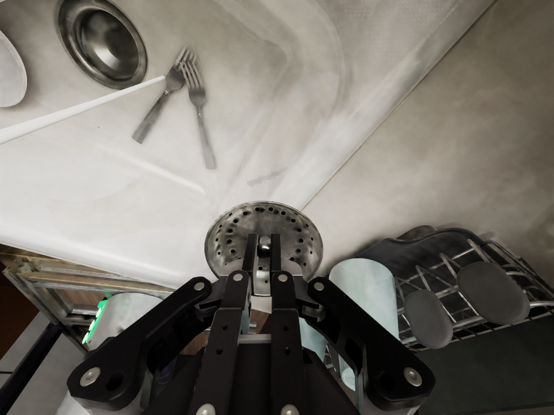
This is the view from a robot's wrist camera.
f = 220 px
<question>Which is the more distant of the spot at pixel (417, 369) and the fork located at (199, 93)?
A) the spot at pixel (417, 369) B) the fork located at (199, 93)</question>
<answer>B</answer>
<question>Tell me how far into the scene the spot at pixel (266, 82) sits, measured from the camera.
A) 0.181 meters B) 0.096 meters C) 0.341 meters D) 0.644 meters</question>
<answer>C</answer>
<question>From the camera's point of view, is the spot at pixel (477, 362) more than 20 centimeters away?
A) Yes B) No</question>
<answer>A</answer>
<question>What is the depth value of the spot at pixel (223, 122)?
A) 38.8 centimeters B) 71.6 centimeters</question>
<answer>A</answer>
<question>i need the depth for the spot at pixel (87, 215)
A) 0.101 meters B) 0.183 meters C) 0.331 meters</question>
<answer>C</answer>
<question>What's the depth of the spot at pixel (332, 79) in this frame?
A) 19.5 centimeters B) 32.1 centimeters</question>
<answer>A</answer>
